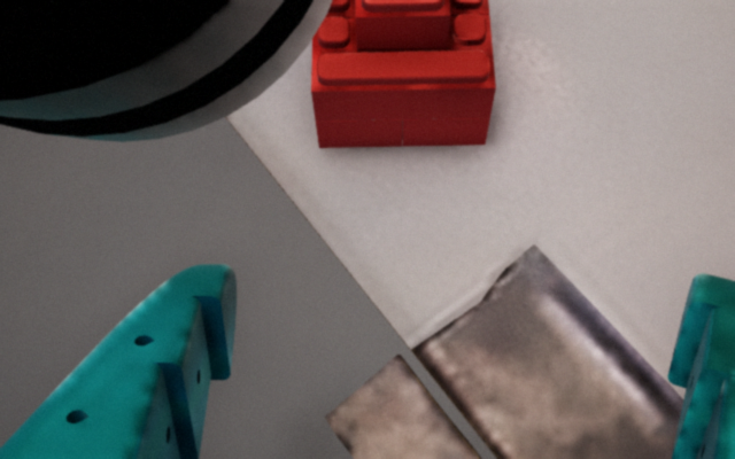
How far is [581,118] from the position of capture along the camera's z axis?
172 mm

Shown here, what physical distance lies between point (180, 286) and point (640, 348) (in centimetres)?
9.3

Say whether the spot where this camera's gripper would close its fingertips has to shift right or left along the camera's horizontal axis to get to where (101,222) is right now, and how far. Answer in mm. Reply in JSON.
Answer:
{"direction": "left", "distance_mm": 48}

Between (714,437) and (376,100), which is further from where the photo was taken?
(376,100)

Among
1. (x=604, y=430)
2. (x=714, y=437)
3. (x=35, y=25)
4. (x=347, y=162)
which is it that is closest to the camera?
(x=35, y=25)

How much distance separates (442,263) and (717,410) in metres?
0.086

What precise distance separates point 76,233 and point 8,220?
0.013m

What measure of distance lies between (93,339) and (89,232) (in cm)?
2.1

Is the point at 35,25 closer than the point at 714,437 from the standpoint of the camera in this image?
Yes

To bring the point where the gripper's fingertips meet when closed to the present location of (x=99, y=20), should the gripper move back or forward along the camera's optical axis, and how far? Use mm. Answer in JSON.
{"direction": "back", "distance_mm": 70}

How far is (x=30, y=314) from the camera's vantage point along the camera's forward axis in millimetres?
154

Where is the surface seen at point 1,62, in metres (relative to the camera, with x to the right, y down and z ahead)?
(-0.012, -0.005, 0.029)

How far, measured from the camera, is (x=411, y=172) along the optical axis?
0.168 m

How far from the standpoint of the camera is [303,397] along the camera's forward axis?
5.76 inches

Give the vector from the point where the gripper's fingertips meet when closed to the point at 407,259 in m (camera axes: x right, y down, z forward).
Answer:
(0.008, 0.001, 0.063)

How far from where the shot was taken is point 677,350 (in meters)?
0.089

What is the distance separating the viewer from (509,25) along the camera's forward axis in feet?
0.599

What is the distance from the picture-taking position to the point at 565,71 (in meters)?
0.177

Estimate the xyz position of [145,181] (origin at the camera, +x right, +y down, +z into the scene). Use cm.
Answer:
(-4.1, -0.9, 16.5)

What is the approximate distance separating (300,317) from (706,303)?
8.1 centimetres

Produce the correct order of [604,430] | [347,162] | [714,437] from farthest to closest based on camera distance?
[347,162] → [604,430] → [714,437]

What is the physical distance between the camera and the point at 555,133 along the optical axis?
17.1 cm

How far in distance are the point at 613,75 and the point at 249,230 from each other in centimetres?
7.9

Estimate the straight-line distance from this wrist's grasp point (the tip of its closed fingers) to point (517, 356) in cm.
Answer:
6.3

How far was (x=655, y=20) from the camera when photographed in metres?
0.182

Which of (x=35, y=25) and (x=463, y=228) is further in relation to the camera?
(x=463, y=228)

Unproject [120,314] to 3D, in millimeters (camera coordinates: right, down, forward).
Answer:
(-43, 15, 153)
